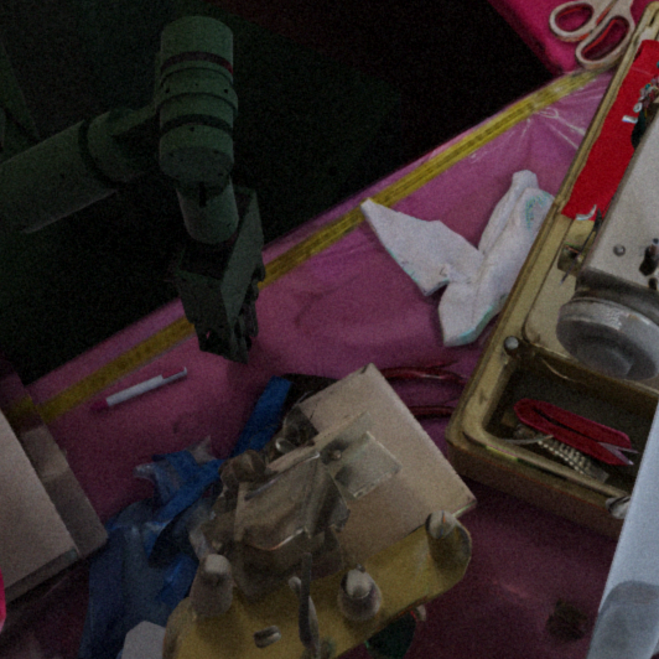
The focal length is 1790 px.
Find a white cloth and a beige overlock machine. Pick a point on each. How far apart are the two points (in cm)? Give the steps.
White cloth: at (483, 292), depth ≈ 163.9 cm
Beige overlock machine: at (299, 501), depth ≈ 139.2 cm
Difference across the image ≈ 23.9 cm
Depth difference = 163.9 − 139.2 = 24.7 cm
Straight-line distance = √(difference across the image² + depth difference²) = √(23.9² + 24.7²) = 34.4 cm
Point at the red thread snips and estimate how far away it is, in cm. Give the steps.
Position in the image: (611, 441)
Edge pixels: (512, 408), (621, 450)
Size in pixels = √((621 − 512)² + (450 − 408)²) = 117 px
Physical size ≈ 10.0 cm
Distance from the camera = focal length × physical size / size in pixels = 1790 × 10.0 / 117 = 153.0 cm
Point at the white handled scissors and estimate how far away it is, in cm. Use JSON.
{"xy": [592, 37], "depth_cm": 176.8}
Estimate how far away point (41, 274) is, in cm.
221.3
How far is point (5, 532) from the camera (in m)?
1.549
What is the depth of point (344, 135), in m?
2.254
